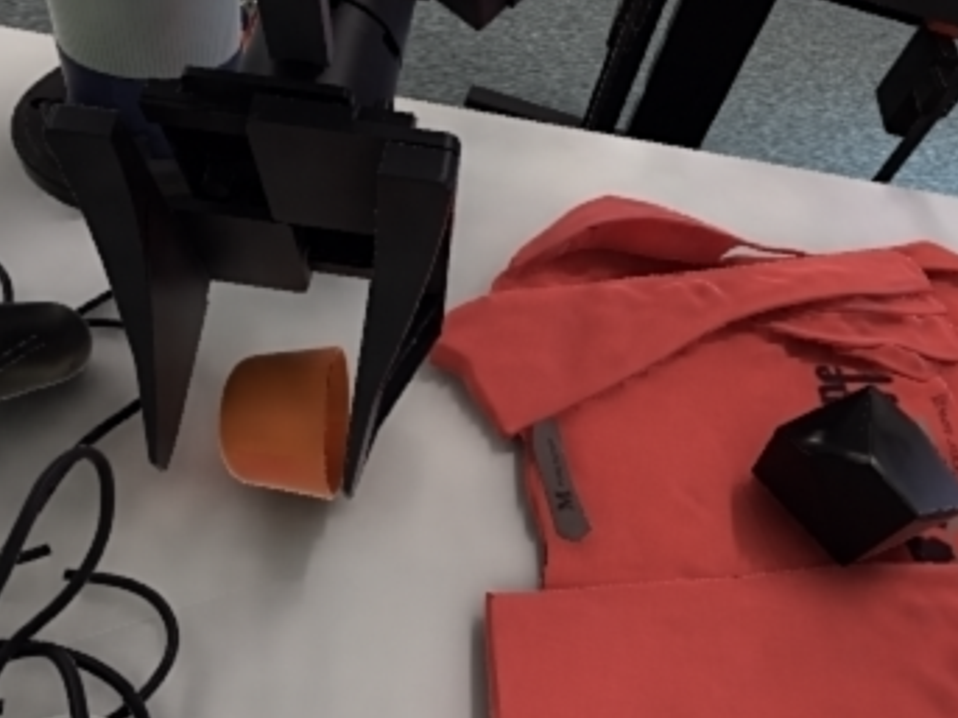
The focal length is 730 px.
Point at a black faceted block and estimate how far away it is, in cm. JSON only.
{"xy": [864, 440], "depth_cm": 28.7}
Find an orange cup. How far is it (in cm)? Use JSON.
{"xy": [283, 428], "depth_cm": 26.0}
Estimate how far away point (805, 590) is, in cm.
29.1
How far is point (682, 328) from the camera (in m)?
0.37
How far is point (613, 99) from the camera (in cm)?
173.0
